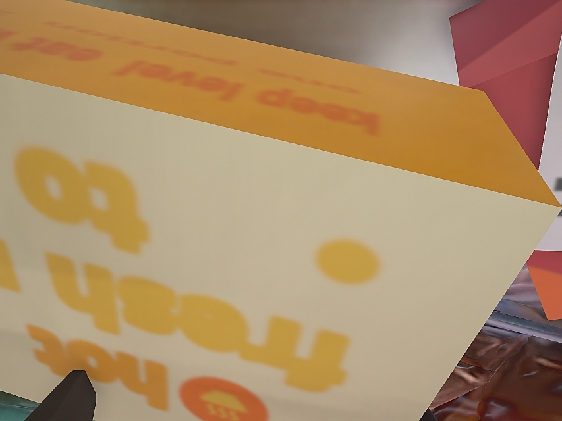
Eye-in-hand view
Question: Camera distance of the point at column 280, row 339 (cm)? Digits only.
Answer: 8.9

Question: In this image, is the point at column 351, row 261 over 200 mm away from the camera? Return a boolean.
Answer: False

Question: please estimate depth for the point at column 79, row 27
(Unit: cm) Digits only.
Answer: 9.3

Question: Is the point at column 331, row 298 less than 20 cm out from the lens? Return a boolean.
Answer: True

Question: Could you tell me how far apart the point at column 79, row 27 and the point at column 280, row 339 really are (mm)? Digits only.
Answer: 78

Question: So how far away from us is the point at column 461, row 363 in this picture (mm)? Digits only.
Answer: 233

